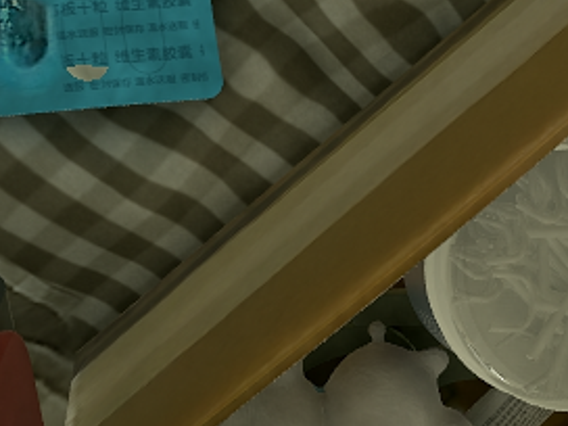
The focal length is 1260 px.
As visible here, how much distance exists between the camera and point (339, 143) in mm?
348

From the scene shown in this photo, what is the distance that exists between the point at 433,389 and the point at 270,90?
97 millimetres

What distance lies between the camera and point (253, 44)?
1.183 ft

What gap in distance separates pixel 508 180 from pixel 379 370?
9.3cm

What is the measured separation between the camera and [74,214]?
0.35 metres

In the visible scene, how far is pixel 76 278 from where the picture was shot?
1.208 ft

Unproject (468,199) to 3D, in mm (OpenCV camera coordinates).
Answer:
(38, -3, 261)

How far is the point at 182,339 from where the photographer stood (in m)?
0.32

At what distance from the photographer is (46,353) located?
0.38 m

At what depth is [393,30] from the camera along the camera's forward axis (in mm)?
360

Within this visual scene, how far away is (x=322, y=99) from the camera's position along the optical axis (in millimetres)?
373

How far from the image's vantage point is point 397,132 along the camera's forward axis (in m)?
0.32

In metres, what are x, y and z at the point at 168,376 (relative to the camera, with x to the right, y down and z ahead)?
(-0.027, 0.039, 0.301)

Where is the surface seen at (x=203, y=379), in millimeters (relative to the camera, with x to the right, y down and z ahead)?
(-18, 37, 285)

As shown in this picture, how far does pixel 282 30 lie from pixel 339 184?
0.06 metres
